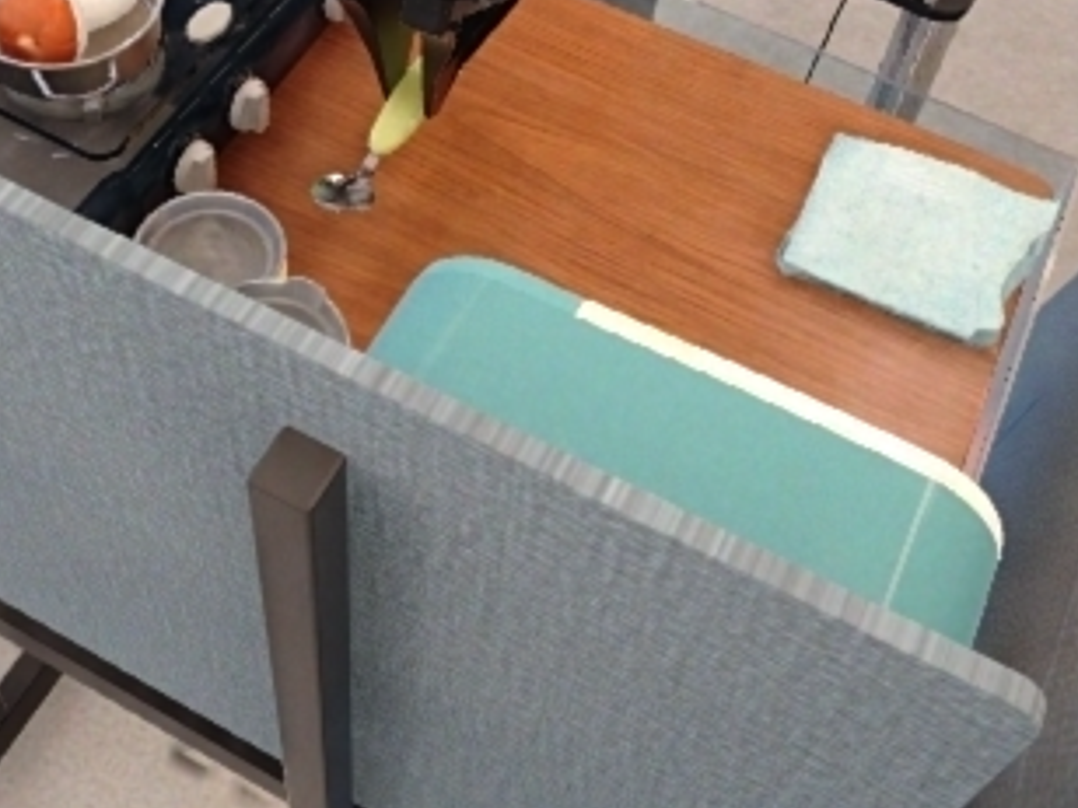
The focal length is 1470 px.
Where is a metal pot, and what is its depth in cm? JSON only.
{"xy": [113, 43], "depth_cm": 71.5}
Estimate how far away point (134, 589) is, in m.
0.604
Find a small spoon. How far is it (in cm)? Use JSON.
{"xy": [327, 197], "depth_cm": 69.2}
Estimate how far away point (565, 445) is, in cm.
48.0
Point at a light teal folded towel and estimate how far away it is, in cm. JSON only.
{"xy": [883, 236], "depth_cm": 73.1}
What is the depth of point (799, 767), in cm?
41.8
